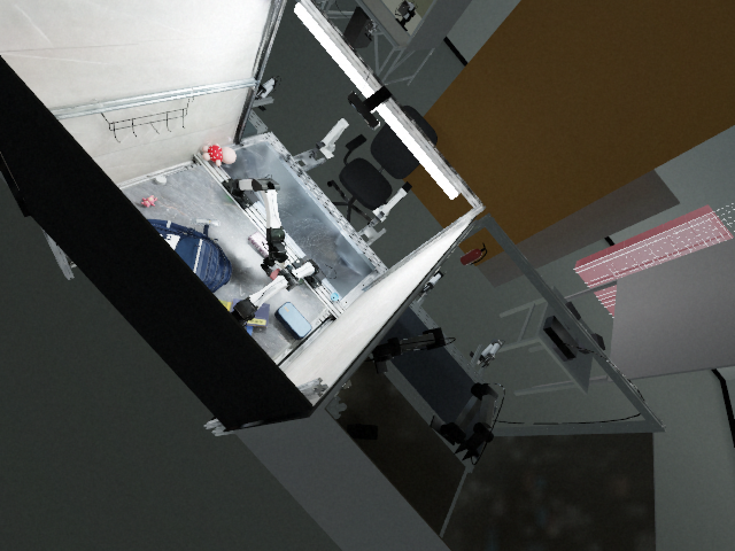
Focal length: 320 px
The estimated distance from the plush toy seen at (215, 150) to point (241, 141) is 0.9 ft.
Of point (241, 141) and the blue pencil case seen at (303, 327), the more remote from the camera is point (241, 141).
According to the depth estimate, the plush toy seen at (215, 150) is 6.0 ft from the camera.
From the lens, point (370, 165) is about 10.2 ft away.
